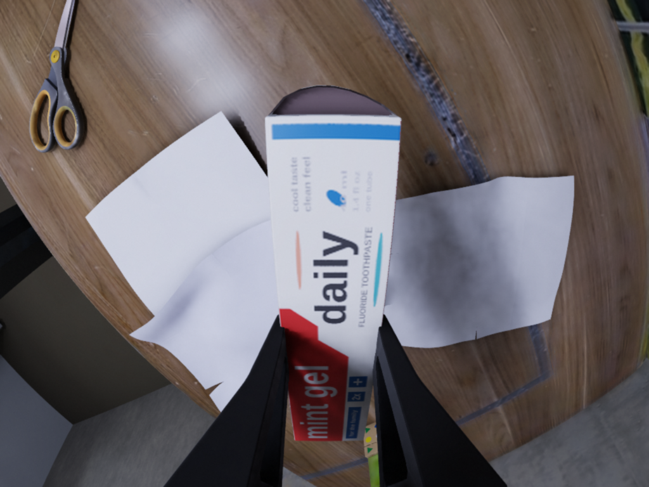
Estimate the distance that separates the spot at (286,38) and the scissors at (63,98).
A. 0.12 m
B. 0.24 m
B.
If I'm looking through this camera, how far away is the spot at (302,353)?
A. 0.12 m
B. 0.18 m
A.
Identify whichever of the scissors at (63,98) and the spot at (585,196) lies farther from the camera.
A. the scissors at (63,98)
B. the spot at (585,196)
B.
